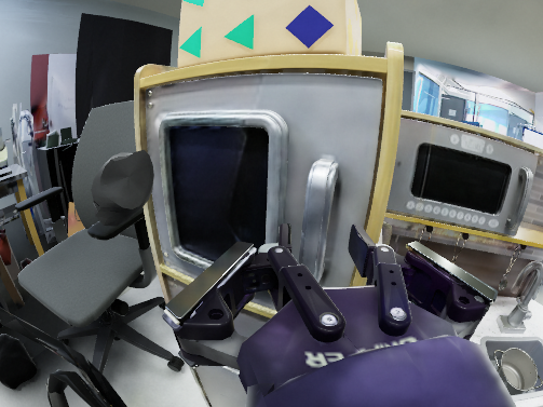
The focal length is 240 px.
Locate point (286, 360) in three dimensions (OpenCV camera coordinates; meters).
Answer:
(0.005, 0.047, 0.061)

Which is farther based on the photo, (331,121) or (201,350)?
(331,121)

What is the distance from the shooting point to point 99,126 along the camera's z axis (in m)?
0.778

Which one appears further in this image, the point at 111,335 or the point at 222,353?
the point at 111,335

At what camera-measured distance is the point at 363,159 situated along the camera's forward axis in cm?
16.5

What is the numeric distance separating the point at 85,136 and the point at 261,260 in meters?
1.074

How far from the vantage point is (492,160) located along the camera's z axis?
280 mm

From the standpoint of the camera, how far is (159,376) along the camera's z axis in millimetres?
737

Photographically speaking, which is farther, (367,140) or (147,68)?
(147,68)

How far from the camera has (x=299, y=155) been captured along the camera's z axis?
185mm

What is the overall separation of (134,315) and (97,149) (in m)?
0.749

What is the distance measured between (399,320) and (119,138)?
0.976m

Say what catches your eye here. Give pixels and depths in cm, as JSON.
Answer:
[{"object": "tap spout", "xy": [528, 267], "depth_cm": 28.2}, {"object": "microwave door", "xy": [445, 191], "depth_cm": 33.7}]

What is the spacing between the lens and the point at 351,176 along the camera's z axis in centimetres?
17.3

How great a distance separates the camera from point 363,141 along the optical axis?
0.161 meters

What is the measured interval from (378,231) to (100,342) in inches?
42.62

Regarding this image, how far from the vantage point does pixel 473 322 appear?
0.069 m

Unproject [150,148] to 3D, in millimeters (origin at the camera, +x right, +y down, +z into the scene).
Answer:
(-143, -65, 253)
